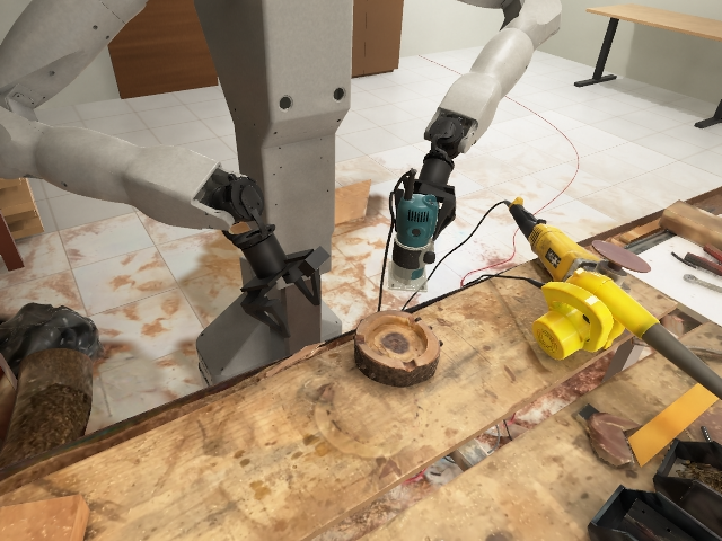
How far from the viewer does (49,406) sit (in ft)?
3.907

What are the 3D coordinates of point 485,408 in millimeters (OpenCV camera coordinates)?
(211, 234, 860)

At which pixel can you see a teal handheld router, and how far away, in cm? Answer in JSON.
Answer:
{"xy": [410, 245], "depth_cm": 93.3}

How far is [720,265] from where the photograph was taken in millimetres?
1188

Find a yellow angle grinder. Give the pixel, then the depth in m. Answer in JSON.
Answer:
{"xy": [557, 250], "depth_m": 1.109}

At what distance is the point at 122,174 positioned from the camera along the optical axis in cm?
75.0

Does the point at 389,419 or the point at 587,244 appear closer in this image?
the point at 389,419

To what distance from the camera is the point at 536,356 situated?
962 mm

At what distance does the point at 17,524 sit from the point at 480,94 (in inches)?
40.17

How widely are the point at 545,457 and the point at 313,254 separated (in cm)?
47.9

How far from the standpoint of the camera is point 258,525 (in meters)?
0.689

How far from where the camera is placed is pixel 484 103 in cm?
100.3

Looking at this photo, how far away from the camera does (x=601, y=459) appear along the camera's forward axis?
79.1cm

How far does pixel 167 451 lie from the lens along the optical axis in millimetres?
774

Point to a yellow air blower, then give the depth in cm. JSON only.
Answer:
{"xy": [598, 303], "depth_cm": 84.7}

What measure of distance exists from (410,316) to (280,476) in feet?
1.220

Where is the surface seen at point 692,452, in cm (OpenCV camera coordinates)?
(50.0, 27.5, 76.6)

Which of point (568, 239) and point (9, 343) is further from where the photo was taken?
point (9, 343)

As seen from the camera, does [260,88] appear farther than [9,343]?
No

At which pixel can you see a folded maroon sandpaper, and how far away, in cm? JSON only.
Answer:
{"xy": [610, 433], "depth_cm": 81.0}

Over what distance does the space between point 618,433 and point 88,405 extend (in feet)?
3.895
